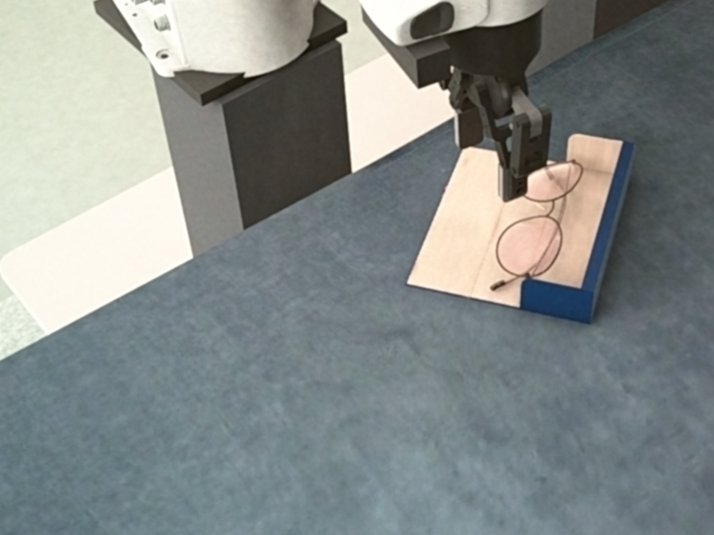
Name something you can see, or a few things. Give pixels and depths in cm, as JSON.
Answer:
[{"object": "eyeglasses", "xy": [512, 243], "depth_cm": 95.6}]

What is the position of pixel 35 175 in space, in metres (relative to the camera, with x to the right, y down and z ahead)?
(-0.586, -0.167, 2.222)

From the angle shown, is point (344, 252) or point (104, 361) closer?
point (104, 361)

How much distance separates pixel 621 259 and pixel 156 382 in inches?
14.60

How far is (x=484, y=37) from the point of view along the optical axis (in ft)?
2.71

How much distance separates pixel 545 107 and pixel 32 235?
144.4cm

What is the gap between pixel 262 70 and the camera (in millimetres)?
1139

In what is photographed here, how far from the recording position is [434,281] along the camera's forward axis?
3.132 feet

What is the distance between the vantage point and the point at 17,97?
238.5cm

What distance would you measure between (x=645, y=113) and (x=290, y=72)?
13.04 inches

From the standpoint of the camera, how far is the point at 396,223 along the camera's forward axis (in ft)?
3.29

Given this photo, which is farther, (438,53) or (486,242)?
(486,242)

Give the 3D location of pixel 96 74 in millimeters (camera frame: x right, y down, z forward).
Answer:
(-518, -384, 2421)

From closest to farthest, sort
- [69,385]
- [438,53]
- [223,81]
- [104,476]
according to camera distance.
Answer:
[438,53], [104,476], [69,385], [223,81]

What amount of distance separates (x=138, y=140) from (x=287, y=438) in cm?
149.8

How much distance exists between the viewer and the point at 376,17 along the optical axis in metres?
0.81

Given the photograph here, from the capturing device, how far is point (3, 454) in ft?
2.85

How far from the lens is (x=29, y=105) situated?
7.760ft
